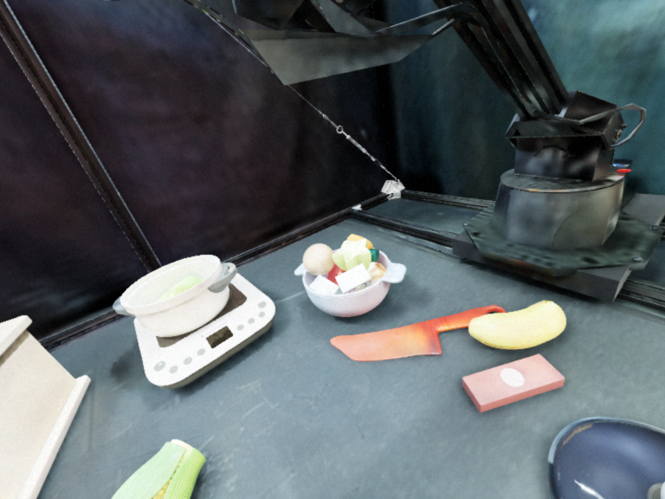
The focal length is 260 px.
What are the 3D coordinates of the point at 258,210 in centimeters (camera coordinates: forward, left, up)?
(57.7, 15.5, 8.4)

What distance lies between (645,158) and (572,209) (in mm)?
269

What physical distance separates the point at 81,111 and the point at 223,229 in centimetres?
25.7

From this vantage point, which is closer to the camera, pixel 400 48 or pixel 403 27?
pixel 403 27

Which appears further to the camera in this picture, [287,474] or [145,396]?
[145,396]

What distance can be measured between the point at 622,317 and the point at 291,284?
421 mm

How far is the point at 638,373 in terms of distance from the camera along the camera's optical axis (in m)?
0.207

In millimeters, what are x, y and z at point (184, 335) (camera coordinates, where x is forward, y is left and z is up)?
(339, 182, -106)

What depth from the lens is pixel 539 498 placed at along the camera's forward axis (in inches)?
6.31

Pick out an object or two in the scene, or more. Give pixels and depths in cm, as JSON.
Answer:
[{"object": "round pot", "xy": [159, 315], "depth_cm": 31.5}, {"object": "round container", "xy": [351, 307], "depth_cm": 31.2}, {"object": "yellow banana", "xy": [531, 327], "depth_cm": 23.4}, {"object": "white kitchen appliance", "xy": [175, 359], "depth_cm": 30.7}, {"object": "toy corn cob", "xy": [146, 474], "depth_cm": 19.1}]

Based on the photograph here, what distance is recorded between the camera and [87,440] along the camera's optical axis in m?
0.280

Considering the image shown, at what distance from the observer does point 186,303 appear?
1.052 ft

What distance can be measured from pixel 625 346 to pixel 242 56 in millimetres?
668

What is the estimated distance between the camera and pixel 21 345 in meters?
0.294

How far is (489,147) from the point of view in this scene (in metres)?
0.528

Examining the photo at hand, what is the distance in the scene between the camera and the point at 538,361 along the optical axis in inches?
8.87

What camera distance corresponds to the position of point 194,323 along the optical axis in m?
0.333

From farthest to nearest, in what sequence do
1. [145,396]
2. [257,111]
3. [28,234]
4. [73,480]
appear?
[257,111], [28,234], [145,396], [73,480]
